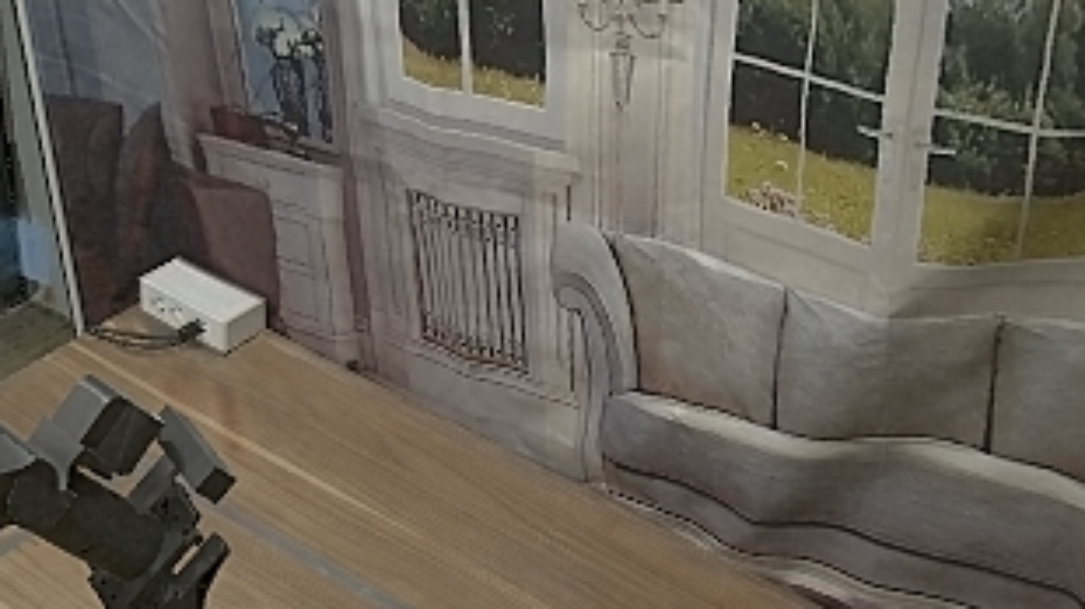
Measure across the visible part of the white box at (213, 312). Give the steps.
True span ≈ 15.9 cm
Opposite edges: (140, 276), (258, 335)
Span in pixels = √((258 − 140)² + (335 − 276)²) = 132 px
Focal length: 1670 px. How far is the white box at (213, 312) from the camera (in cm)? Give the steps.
Depth = focal length × true span ÷ span in pixels = 1670 × 15.9 ÷ 132 = 201.2 cm
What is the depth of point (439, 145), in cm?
165.5
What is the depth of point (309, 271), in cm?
190.2
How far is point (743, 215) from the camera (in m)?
1.48
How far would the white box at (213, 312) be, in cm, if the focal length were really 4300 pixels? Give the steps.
Depth = focal length × true span ÷ span in pixels = 4300 × 15.9 ÷ 132 = 518.0 cm
